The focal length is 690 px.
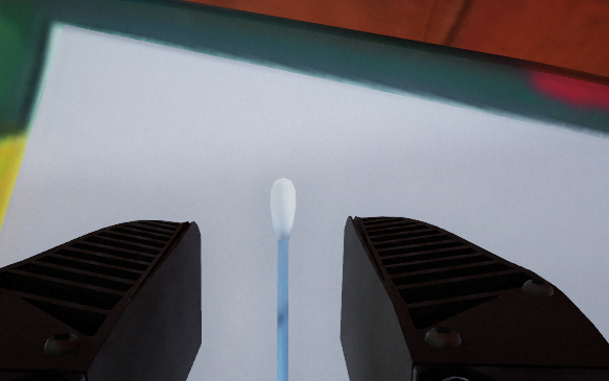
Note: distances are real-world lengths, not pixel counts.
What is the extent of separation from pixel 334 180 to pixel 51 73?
0.233 ft

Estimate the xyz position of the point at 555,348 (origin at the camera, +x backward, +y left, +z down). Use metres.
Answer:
(-0.074, -0.027, 0.017)

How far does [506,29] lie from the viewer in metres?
0.312

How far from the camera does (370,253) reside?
105 mm

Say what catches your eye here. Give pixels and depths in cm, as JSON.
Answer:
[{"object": "blue cotton swab", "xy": [282, 206], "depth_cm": 15.0}]

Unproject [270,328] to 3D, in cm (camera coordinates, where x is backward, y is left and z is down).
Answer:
(-15.1, 0.8, 3.0)

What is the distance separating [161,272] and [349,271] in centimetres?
3.6

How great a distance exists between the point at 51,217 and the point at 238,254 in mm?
43

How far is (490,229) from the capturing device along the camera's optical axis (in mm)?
156

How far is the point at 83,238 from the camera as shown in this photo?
0.364 feet

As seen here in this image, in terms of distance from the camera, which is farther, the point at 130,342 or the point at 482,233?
the point at 482,233

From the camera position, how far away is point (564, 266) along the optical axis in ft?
0.505

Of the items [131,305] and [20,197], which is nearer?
[131,305]

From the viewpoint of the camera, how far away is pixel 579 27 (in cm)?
29.5

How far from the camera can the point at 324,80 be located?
16.2 cm

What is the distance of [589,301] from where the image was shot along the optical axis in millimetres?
153

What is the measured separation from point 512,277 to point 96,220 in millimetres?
96
